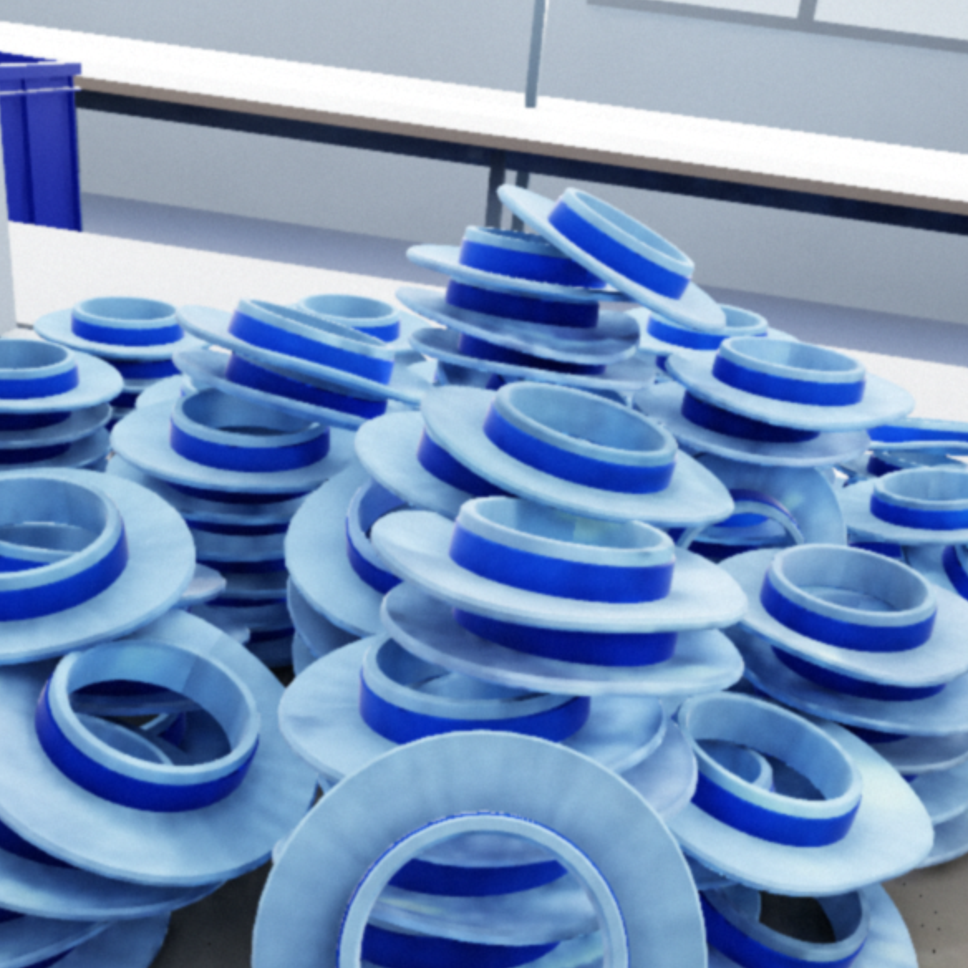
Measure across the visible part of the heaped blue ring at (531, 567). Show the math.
Actual size ≈ 13.5 cm
Opposite edges: (371, 531), (747, 606)
Size in the image = √((747 - 371)² + (606 - 531)²) = 383 px
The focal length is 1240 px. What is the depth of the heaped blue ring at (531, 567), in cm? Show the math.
Depth = focal length · actual size / size in the image = 1240 · 13.5 / 383 = 43.7 cm
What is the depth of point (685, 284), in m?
0.631
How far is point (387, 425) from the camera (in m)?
0.559
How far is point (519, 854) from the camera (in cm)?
39.1
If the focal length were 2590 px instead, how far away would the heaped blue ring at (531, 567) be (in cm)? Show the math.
Depth = focal length · actual size / size in the image = 2590 · 13.5 / 383 = 91.3 cm
